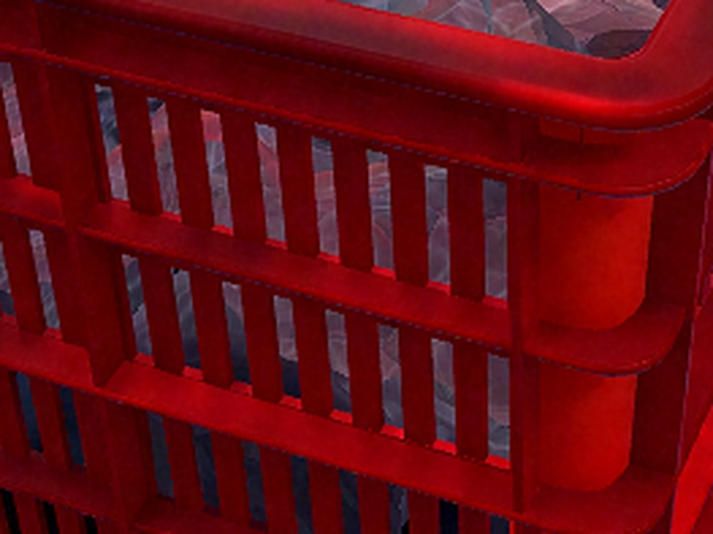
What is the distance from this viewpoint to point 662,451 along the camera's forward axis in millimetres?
620

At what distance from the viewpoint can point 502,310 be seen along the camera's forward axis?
0.58 meters

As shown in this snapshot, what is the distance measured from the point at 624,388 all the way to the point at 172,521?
17.3cm

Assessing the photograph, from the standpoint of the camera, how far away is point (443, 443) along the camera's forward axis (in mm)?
636

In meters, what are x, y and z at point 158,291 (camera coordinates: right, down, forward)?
(-0.058, 0.007, 0.642)

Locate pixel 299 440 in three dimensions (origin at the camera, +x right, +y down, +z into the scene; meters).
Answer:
(-0.017, 0.051, 0.640)

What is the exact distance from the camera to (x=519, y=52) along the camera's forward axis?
522 mm

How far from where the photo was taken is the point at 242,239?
2.006 feet

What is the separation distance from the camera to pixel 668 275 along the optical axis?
57.9 centimetres

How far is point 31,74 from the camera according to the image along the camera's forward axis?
60.4cm

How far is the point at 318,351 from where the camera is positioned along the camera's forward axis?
0.63 meters

